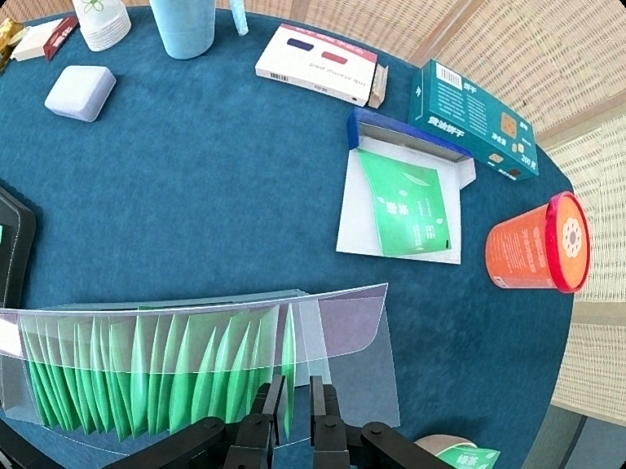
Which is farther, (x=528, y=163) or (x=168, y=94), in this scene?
(x=528, y=163)

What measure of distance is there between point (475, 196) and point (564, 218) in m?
0.125

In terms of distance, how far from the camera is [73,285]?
0.635ft

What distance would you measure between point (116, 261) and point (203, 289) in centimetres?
9.6

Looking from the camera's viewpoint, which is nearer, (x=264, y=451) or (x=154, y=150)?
(x=264, y=451)

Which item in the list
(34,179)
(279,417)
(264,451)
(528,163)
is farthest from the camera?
(528,163)

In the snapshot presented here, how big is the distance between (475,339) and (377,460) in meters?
0.264

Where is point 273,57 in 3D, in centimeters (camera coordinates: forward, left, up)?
(24.9, 4.4, 19.8)

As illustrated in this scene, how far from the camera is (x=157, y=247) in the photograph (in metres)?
0.219

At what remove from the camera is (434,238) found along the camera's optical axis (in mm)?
260

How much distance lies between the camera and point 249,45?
267 millimetres

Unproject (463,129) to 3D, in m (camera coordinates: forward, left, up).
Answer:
(0.256, -0.172, 0.120)

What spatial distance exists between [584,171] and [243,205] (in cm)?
88.7

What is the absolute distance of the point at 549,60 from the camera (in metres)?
0.424

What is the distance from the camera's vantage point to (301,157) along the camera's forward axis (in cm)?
25.8

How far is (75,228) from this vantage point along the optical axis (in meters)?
0.201

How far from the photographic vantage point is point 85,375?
0.115 metres
